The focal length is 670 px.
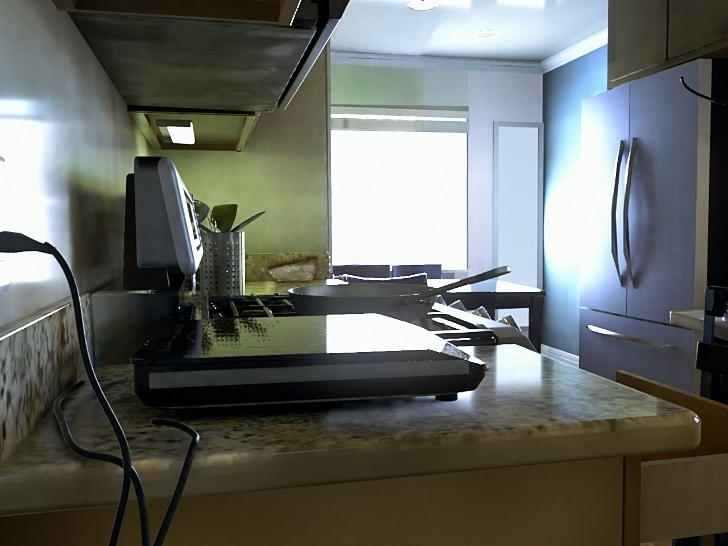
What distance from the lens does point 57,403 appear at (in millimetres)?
672

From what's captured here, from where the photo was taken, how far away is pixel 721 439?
2.799 feet

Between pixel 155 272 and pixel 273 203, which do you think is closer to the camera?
pixel 155 272

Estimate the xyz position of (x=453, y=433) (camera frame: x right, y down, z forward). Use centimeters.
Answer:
(8.0, 14.4, 59.6)

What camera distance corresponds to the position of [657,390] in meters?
0.974

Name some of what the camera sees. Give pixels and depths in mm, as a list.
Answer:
- plastic bag [304,267]: 2464 mm
- silver frying pan [316,303]: 1070 mm
- metal utensil holder [230,238]: 1780 mm
- black electric appliance [201,354]: 643 mm

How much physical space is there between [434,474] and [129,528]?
0.887 feet

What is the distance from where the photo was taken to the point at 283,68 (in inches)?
49.15

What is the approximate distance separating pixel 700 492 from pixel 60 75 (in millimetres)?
951

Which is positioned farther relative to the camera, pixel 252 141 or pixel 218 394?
pixel 252 141

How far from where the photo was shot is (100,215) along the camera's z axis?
1.184 meters

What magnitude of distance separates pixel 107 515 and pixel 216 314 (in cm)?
99.1

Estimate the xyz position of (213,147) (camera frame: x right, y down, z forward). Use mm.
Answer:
(-542, -451, 2401)

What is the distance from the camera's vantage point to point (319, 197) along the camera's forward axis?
2.516 m

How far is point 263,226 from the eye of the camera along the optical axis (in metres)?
2.475

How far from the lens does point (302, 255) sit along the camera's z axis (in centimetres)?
249.1

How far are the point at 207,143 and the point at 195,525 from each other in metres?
1.960

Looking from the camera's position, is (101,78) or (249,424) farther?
(101,78)
